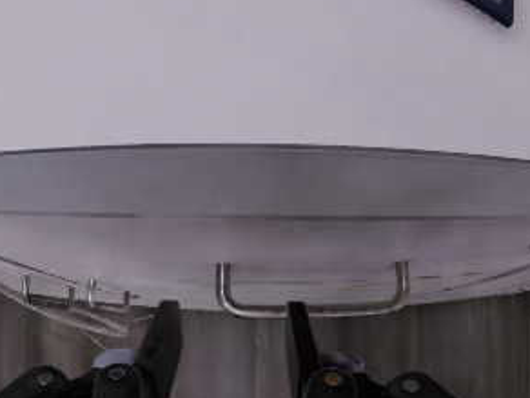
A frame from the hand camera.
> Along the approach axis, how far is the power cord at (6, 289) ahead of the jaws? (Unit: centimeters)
15.6 centimeters more.
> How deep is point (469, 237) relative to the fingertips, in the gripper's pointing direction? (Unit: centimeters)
1.7 centimeters or so.
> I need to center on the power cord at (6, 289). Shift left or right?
Should be left.
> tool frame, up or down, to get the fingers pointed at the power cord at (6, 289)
Go down.
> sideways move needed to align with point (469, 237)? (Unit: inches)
Estimate: 4.1 inches to the right.
